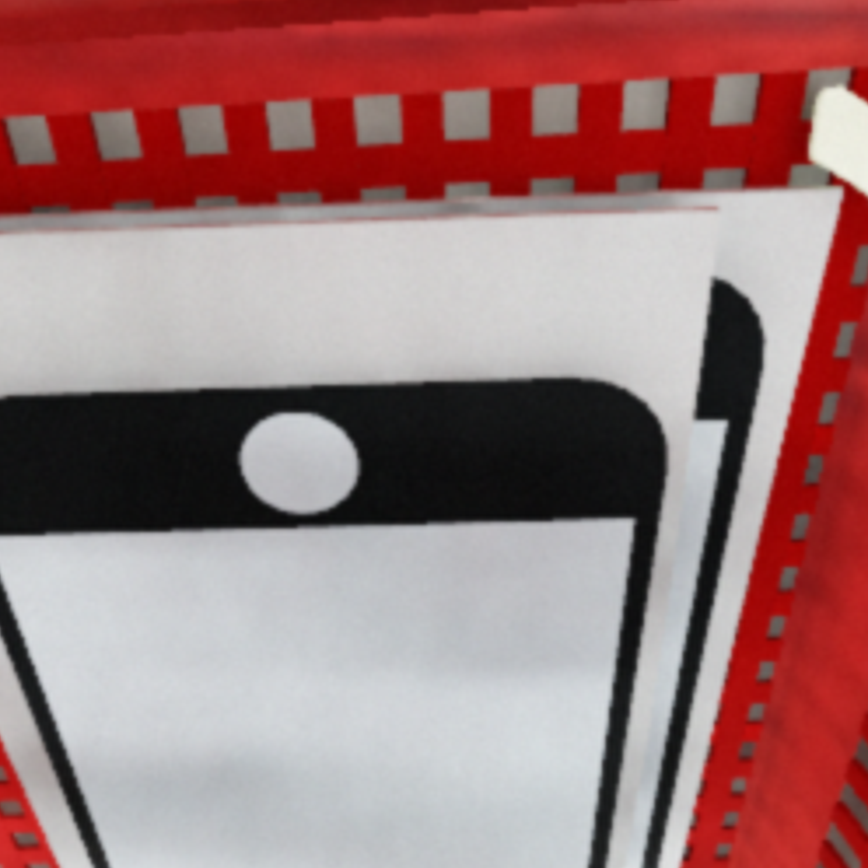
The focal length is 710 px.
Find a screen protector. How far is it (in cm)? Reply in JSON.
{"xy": [386, 855], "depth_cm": 9.7}
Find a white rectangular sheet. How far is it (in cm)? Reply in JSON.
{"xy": [141, 330], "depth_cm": 6.5}
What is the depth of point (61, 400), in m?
0.07
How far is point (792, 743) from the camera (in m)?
0.10
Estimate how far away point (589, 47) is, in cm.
6.3
